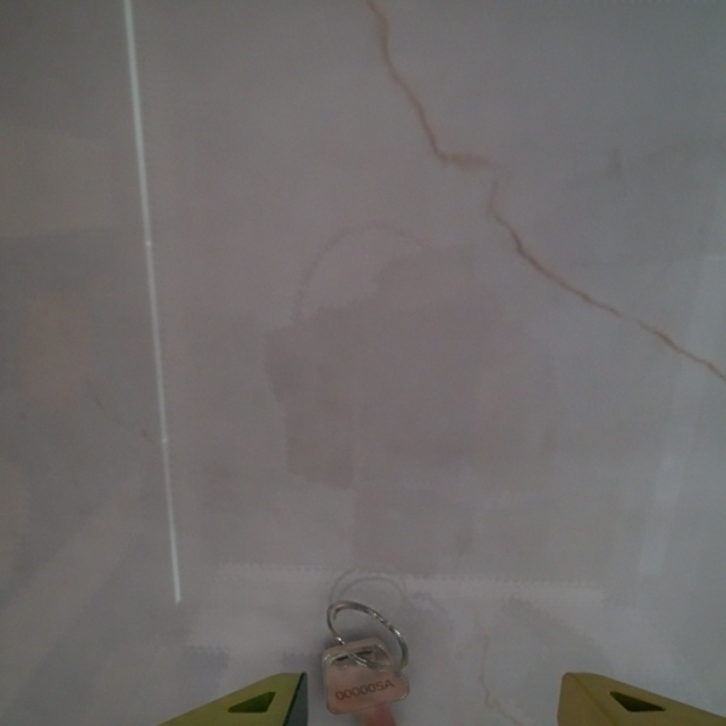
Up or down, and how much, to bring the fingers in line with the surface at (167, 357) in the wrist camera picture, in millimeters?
up: 51
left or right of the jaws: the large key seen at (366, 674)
left
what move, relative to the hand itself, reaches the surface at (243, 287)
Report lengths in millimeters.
left: 39 / up: 68 / forward: 38
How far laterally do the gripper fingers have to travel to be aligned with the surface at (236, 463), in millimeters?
left: 43
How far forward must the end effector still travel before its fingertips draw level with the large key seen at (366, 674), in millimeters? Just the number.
36
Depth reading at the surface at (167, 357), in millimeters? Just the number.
122
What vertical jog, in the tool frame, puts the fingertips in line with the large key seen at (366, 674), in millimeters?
down: 35
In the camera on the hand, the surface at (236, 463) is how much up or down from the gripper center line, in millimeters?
up: 25
